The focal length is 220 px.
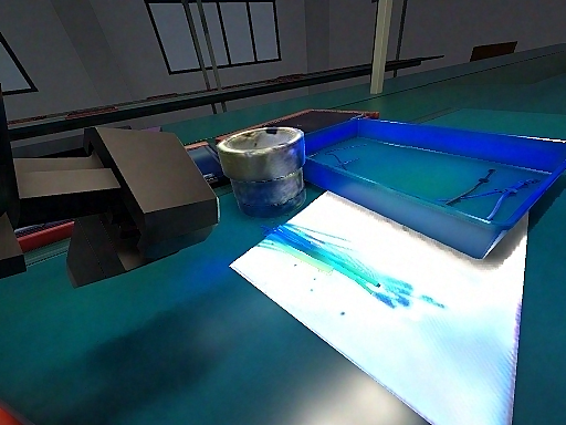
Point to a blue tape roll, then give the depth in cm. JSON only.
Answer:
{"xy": [266, 197], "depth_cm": 26.5}

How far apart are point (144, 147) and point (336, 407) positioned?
0.548ft

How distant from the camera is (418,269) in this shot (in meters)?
0.191

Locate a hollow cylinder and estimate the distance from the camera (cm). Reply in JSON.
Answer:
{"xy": [233, 153], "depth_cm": 24.0}

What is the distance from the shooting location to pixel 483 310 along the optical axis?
0.156m

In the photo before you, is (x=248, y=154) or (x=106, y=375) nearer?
(x=106, y=375)

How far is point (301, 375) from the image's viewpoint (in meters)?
0.137

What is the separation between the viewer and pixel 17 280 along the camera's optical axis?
240 mm

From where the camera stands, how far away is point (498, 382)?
0.402ft

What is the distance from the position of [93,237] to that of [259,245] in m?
0.153

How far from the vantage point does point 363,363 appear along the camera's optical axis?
0.137 metres

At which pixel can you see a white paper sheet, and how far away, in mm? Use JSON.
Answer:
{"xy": [461, 334], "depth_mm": 145}

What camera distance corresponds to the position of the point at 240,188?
10.61 inches

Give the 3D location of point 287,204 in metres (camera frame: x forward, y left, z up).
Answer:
(0.278, -0.006, 0.010)

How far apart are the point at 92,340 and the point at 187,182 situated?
17.1 centimetres

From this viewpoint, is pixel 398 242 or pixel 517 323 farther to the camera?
pixel 398 242

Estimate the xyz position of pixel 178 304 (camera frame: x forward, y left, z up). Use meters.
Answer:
(0.190, 0.091, -0.080)

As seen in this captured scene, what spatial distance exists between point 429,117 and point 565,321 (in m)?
0.598

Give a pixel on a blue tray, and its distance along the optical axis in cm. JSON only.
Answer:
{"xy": [391, 170], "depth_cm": 34.9}

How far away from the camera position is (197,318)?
17.8 centimetres

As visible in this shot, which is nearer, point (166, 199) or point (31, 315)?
point (166, 199)
